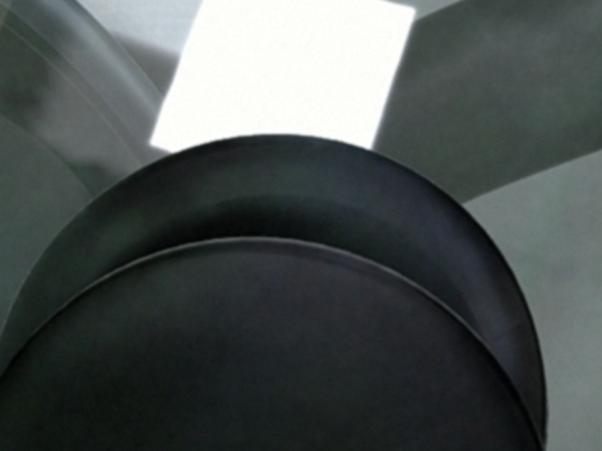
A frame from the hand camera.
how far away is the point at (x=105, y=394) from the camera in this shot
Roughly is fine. Approx. 0.08 metres
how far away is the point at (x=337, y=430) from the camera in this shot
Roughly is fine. Approx. 0.08 metres
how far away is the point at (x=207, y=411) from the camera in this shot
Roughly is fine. Approx. 0.08 metres
